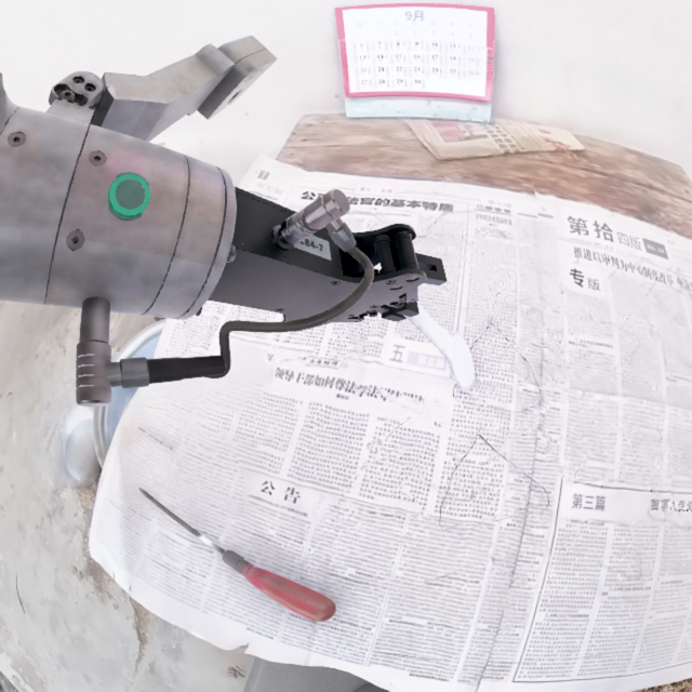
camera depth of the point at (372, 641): 205 mm
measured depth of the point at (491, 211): 388 mm
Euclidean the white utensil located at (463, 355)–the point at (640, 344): 205 mm
